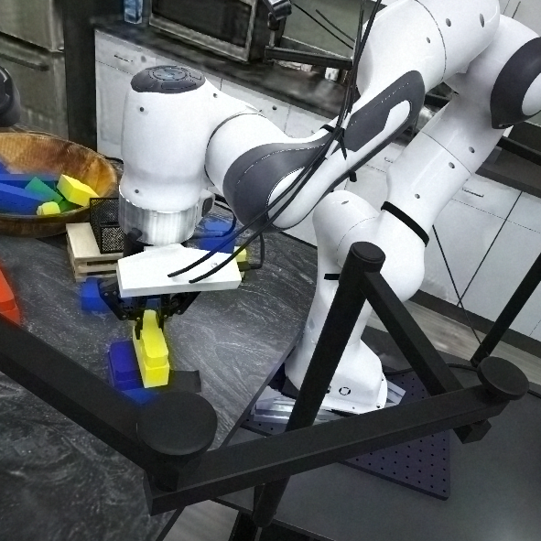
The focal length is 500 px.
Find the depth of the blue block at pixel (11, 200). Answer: 1004mm.
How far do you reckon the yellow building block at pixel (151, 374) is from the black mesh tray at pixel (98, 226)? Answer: 359mm.
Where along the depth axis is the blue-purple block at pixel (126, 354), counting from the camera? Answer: 726mm.
